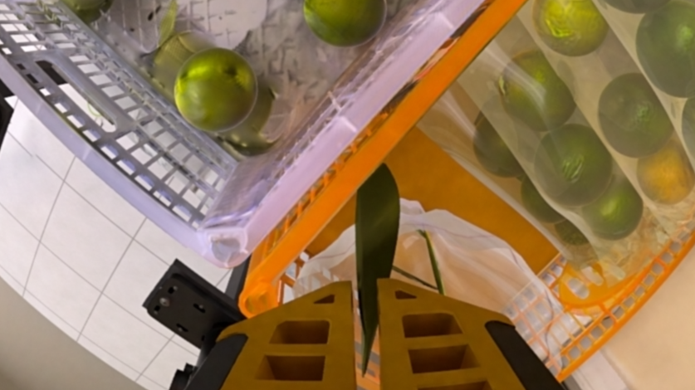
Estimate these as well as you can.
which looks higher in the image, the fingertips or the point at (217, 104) the point at (217, 104)
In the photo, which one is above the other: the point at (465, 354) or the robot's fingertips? the robot's fingertips
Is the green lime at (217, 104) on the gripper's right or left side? left
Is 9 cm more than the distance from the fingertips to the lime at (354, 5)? no
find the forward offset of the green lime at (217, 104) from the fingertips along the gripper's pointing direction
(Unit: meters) 0.155
